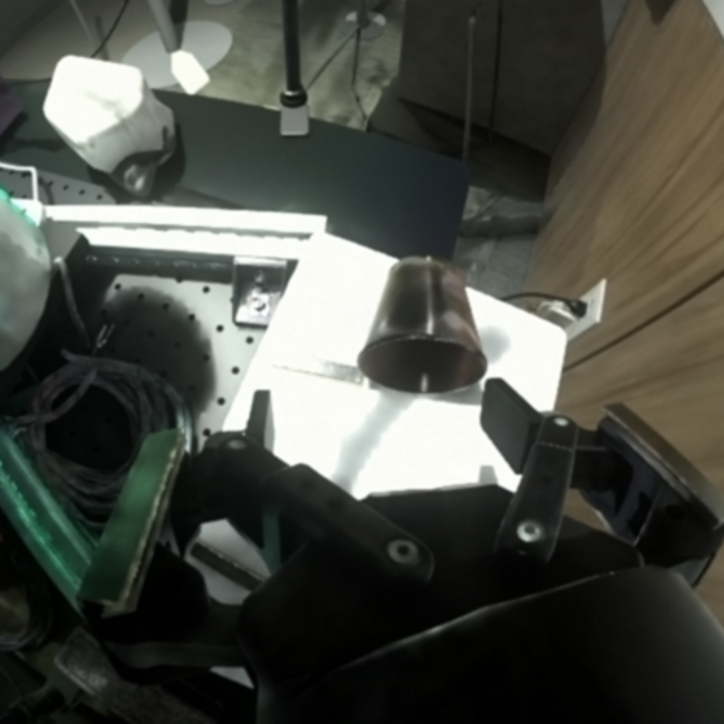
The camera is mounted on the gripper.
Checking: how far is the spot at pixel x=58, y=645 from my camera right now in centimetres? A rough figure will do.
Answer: around 24 cm
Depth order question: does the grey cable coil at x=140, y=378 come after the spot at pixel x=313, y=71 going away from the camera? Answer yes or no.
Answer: no
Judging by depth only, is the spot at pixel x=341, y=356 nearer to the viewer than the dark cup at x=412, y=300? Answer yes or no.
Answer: no
